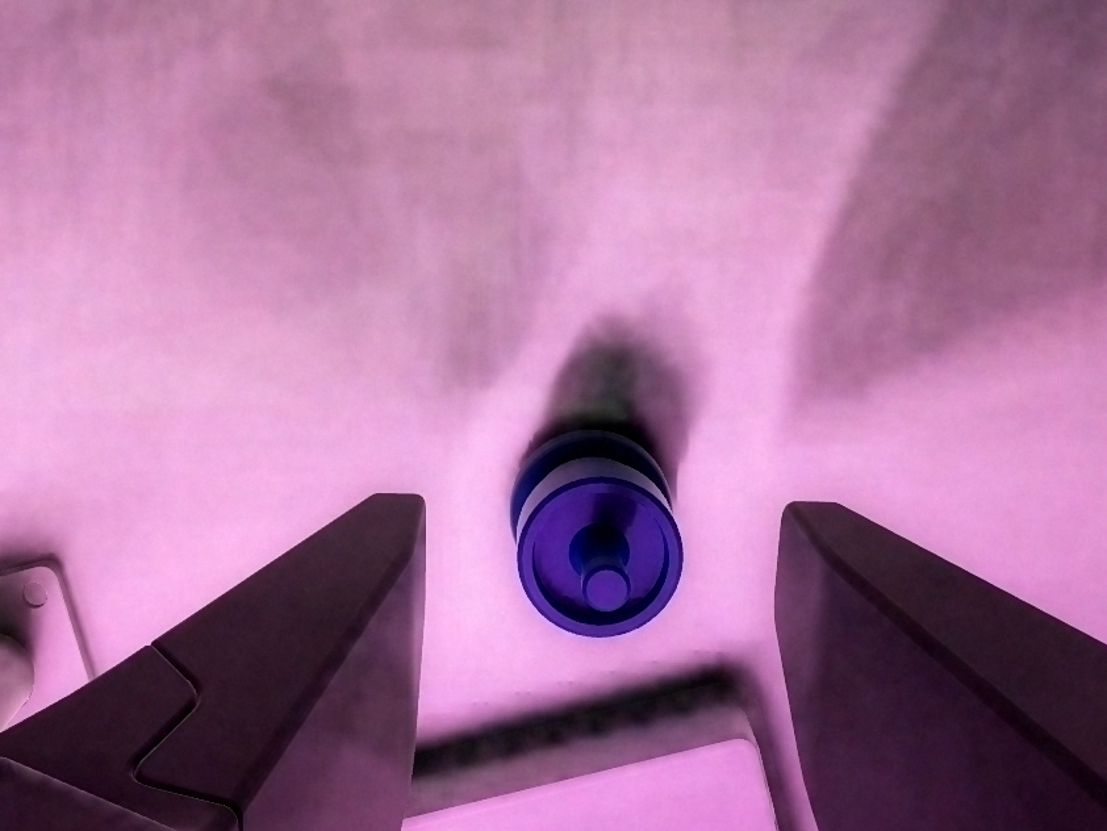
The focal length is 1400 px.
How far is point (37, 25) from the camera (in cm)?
12.3
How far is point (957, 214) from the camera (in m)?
0.125
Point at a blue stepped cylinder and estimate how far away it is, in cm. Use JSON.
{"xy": [592, 526], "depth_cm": 11.4}
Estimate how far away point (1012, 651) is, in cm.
7.7
